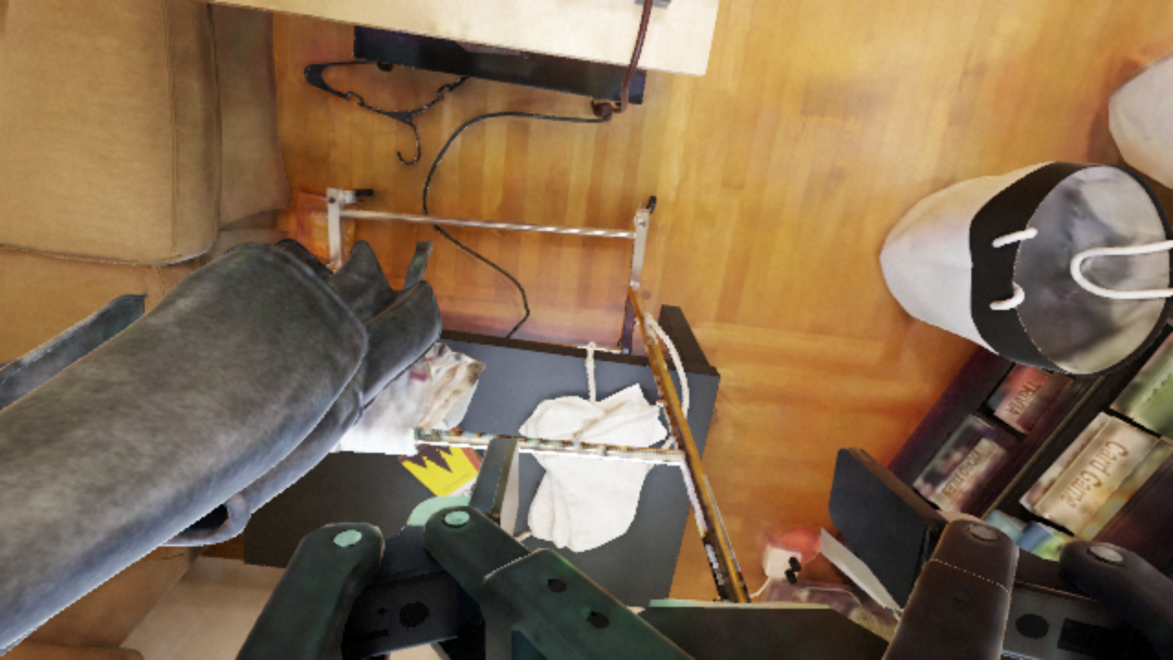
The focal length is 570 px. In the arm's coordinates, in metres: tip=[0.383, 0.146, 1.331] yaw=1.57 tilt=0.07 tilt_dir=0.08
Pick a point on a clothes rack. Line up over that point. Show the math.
Clothes rack: pixel (712, 532)
Where the gripper would land: (591, 176)
Error right in the image ≈ 0.101 m
Error up in the image ≈ -0.245 m
Image right, in the arm's axes = (cos(yaw), sin(yaw)) = (cos(1.57), sin(1.57)) = (0.001, 1.000)
Image up, in the arm's axes = (-sin(yaw), cos(yaw)) = (-1.000, 0.001)
Move = error right * image right + error up * image up = 0.101 * (0.001, 1.000) + (-0.245) * (-1.000, 0.001) = (0.245, 0.101) m
Goal = tip + move = (0.383, 0.146) + (0.245, 0.101) = (0.628, 0.247) m
Distance to move = sqrt(0.245^2 + 0.101^2) = 0.265 m
Lined up already (within 0.02 m)? 0.265 >= 0.02, so no
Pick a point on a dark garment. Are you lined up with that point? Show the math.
Dark garment: pixel (131, 387)
Where the gripper would land: (591, 176)
Error right in the image ≈ -0.269 m
Error up in the image ≈ -0.052 m
Image right, in the arm's axes = (cos(yaw), sin(yaw)) = (cos(1.57), sin(1.57)) = (0.001, 1.000)
Image up, in the arm's axes = (-sin(yaw), cos(yaw)) = (-1.000, 0.001)
Move = error right * image right + error up * image up = -0.269 * (0.001, 1.000) + (-0.052) * (-1.000, 0.001) = (0.052, -0.269) m
Goal = tip + move = (0.383, 0.146) + (0.052, -0.269) = (0.435, -0.123) m
Distance to move = sqrt(0.052^2 + (-0.269)^2) = 0.274 m
Lined up (within 0.02 m)? 0.274 >= 0.02, so no
